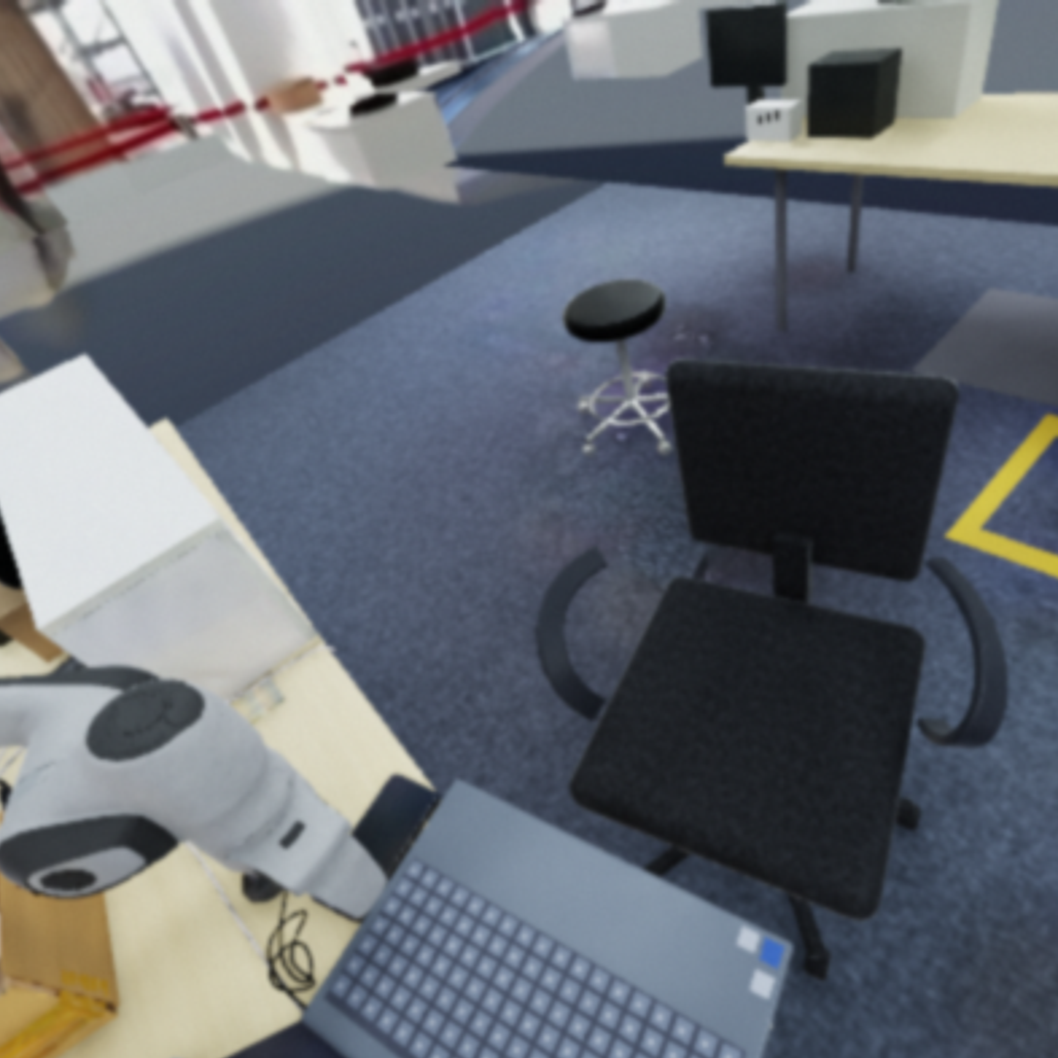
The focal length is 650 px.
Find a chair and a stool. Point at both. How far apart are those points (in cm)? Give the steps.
Chair: at (776, 752), depth ~ 96.9 cm
Stool: at (598, 310), depth ~ 205.8 cm
Difference in the image plane ~ 107.2 cm
Depth difference = 205.8 - 96.9 = 108.9 cm
Distance = sqrt(difference in the image plane**2 + depth difference**2) = sqrt(107.2**2 + 108.9**2) = 152.8 cm
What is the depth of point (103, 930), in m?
0.689
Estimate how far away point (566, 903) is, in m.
0.613
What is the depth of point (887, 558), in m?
1.037
